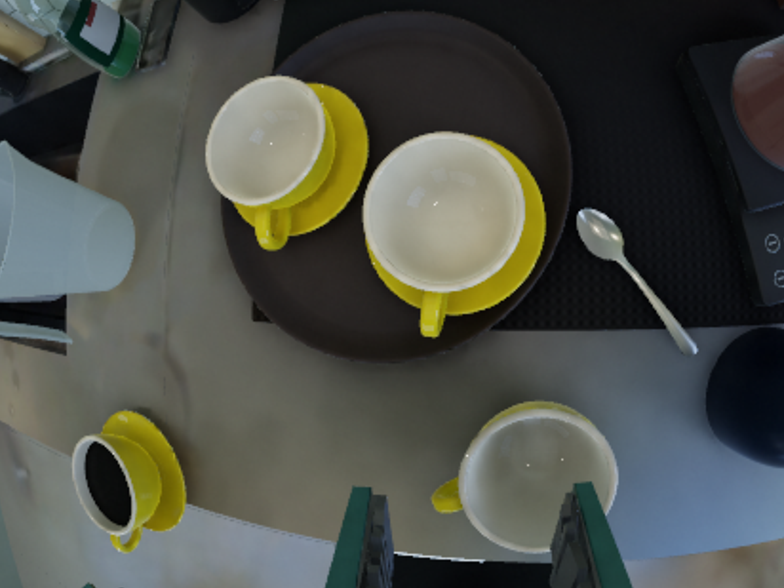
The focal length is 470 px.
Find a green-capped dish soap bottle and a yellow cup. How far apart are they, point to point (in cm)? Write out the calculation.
Green-capped dish soap bottle: pixel (69, 6), depth: about 31.5 cm
Yellow cup: pixel (465, 233), depth: about 31.6 cm
Offset across the image: about 45.7 cm
Depth offset = 31.6 - 31.5 = 0.1 cm
Total distance = sqrt(offset across the image^2 + depth offset^2) = sqrt(45.7^2 + 0.1^2) = 45.7 cm
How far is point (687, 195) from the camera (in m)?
0.311
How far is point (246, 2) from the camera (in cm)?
36.2
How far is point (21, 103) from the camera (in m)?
0.511
